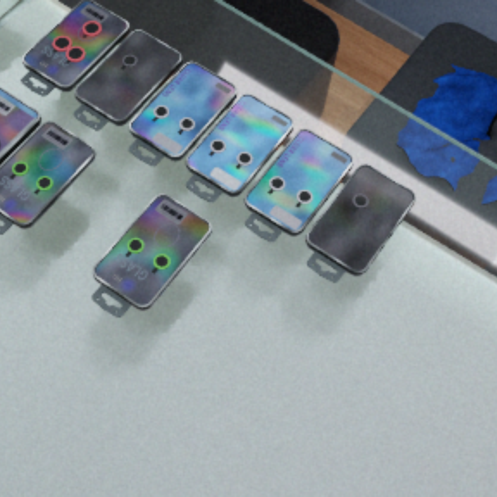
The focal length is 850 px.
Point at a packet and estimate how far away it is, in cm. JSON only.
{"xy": [132, 278], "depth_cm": 65.5}
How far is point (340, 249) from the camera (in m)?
0.67
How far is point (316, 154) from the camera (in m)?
0.71
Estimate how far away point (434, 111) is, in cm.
129.9
